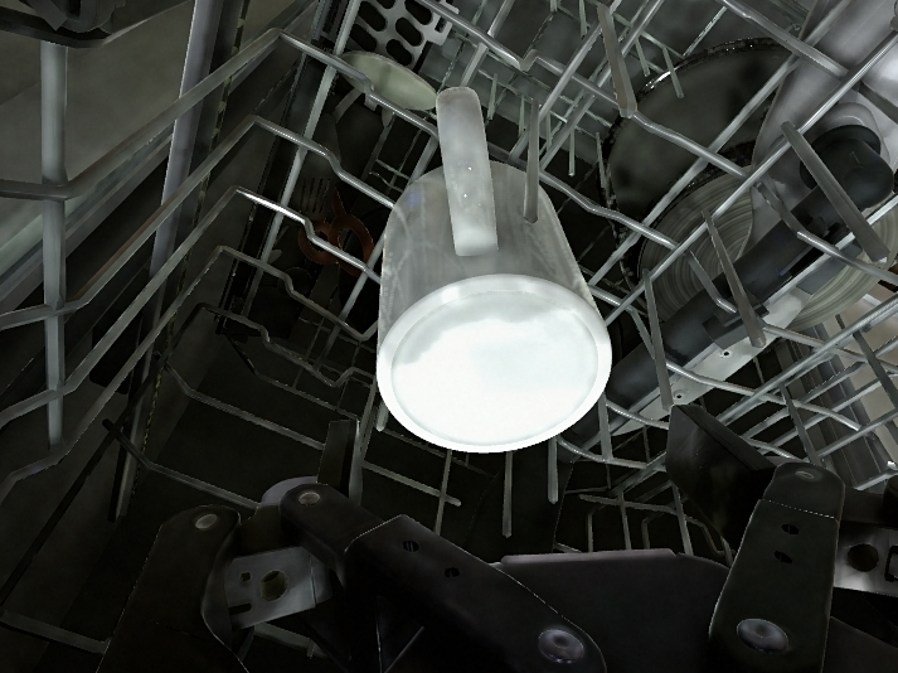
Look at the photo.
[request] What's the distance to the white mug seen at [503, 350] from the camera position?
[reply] approximately 19.4 centimeters
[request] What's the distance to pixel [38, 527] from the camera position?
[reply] approximately 38.5 centimeters
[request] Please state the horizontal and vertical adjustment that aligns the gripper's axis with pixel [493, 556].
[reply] 2.7 centimeters to the right, then 15.8 centimeters down
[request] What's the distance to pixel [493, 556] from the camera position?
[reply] approximately 35.6 centimeters
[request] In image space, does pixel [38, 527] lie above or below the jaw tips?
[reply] below
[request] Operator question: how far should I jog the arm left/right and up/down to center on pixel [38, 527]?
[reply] 27.3 centimeters to the left, then 15.8 centimeters down
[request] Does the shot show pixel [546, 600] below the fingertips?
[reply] yes
